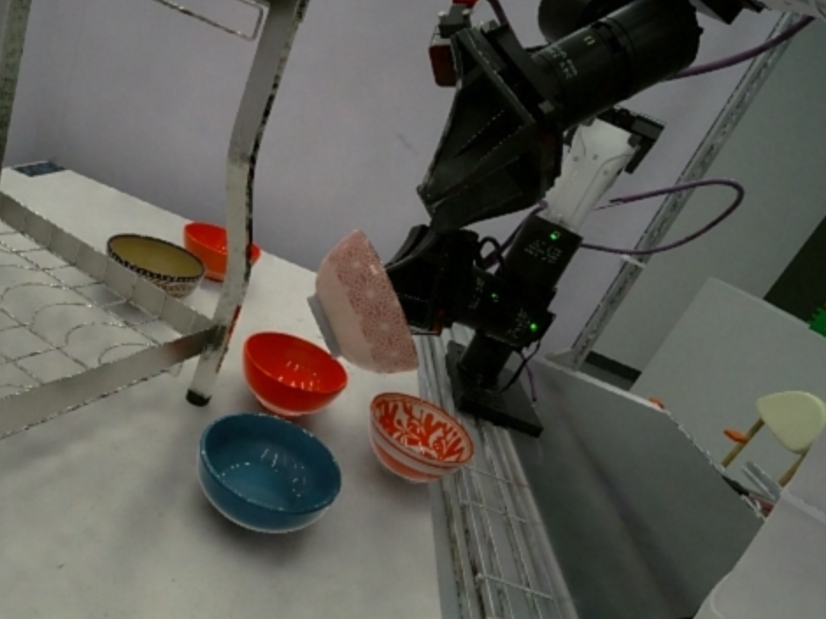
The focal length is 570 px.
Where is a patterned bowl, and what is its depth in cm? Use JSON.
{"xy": [360, 293], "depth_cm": 39.4}
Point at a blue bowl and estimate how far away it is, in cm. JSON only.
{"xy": [246, 467], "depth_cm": 49.3}
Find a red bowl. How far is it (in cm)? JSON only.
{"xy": [300, 367], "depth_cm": 64.4}
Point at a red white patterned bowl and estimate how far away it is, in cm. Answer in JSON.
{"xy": [402, 453], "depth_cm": 53.4}
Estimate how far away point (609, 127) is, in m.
0.604
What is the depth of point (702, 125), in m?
0.992
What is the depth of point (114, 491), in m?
0.421
